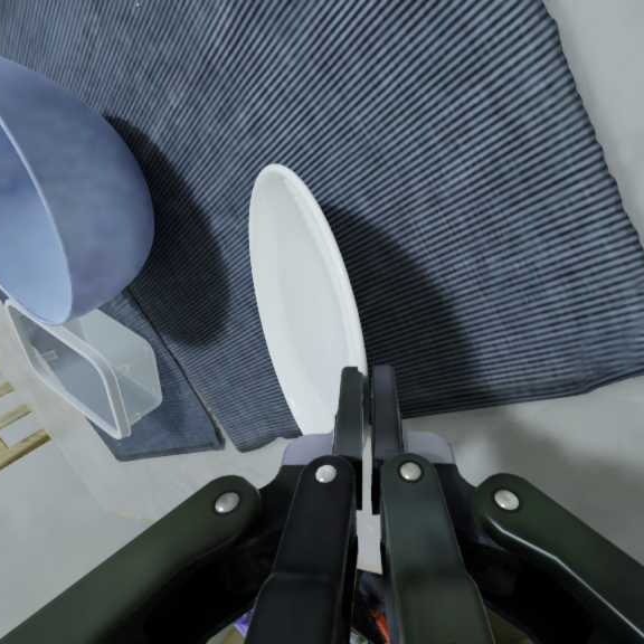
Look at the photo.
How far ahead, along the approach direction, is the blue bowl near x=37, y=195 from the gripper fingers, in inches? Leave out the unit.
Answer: 6.9
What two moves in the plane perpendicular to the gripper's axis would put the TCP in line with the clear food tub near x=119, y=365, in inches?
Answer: 8.3 to the left, then 3.7 down
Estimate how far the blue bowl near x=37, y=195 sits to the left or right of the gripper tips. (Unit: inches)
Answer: 9.5 to the left
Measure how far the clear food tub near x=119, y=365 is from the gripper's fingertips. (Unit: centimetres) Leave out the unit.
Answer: 27.7
